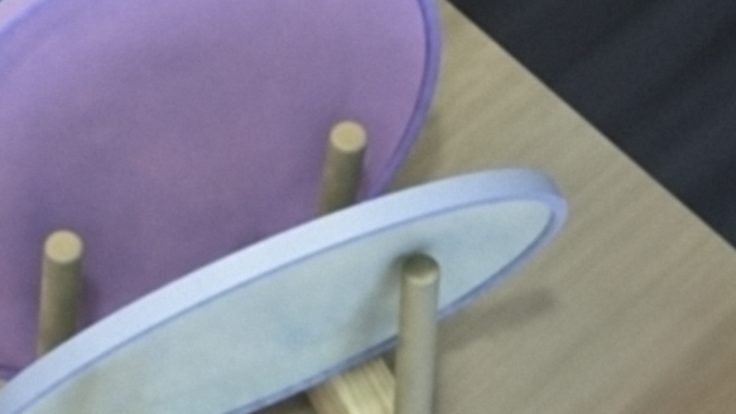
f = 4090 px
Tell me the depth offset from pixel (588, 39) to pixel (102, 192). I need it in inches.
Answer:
-48
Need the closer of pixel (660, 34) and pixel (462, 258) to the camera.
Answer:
pixel (462, 258)
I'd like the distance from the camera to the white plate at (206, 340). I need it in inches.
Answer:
29
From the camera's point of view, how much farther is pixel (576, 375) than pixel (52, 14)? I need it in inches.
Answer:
4
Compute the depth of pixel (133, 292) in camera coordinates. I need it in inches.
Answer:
31
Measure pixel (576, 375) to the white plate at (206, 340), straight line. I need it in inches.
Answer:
4
